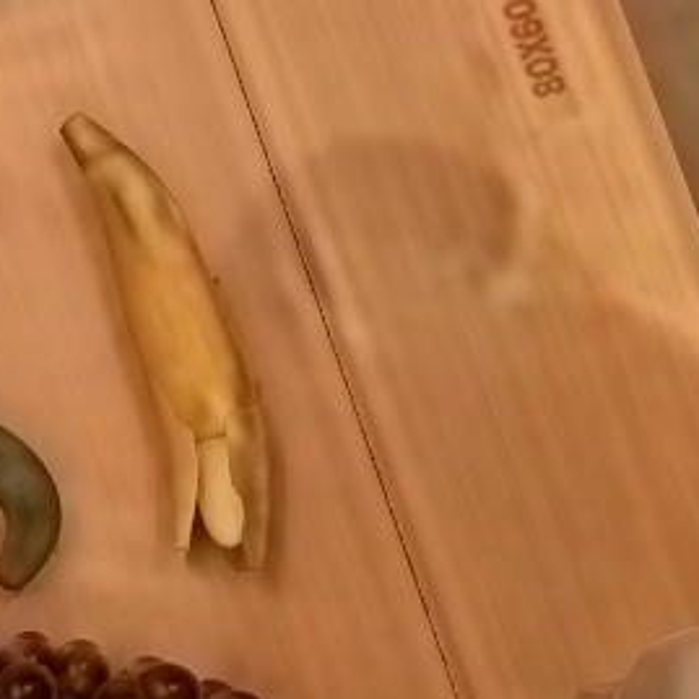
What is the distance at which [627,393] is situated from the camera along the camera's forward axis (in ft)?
3.210

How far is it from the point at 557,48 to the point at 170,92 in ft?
0.470

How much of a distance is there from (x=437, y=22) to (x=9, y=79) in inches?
6.08

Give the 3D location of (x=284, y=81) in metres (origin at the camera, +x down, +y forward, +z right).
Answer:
(-0.092, 0.965, -0.022)

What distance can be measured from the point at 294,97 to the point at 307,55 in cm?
1.6

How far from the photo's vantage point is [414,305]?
37.88 inches

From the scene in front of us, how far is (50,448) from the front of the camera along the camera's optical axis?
3.003ft

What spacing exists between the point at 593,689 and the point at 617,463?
168 mm

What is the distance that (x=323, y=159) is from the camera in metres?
0.963

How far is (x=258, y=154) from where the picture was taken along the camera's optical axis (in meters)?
0.957

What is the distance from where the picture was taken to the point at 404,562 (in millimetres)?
942

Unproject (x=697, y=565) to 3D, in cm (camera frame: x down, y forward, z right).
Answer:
(7.4, 97.3, 12.0)

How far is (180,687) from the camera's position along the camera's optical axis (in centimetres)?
87.5

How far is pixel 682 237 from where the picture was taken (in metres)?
0.997
